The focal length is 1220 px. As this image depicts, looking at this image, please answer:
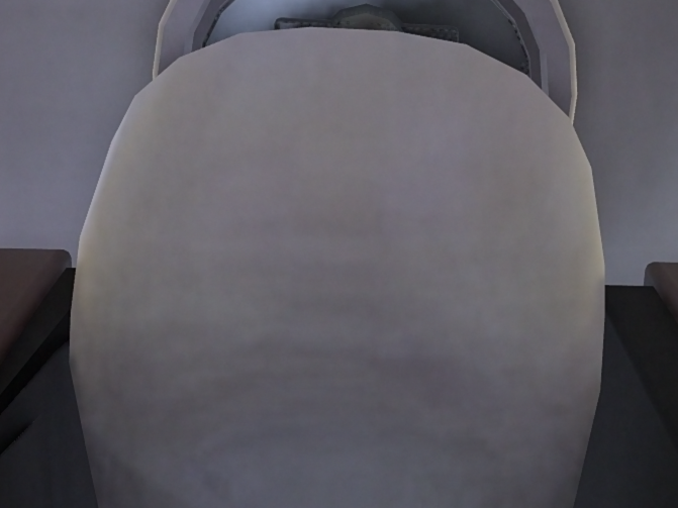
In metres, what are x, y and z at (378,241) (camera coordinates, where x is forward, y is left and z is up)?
(0.045, -0.001, 0.000)

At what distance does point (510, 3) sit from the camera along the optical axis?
7.3cm

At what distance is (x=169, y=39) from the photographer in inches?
2.93

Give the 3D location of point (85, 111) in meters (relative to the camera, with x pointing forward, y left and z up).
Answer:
(0.103, 0.021, 0.012)

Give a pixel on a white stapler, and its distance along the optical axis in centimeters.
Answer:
[414,238], 4.5 centimeters

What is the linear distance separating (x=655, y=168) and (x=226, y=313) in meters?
0.066

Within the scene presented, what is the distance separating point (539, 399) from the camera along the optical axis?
46 mm

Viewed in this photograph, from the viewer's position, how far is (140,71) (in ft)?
0.333

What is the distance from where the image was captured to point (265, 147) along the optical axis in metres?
0.048

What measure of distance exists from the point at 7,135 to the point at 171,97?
0.056 m

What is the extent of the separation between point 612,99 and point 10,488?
69 mm

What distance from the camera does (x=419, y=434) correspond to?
4.6 cm

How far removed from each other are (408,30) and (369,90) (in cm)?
2.4

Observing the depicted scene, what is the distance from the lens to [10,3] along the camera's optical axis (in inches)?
3.94

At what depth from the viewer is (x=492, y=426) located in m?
0.046
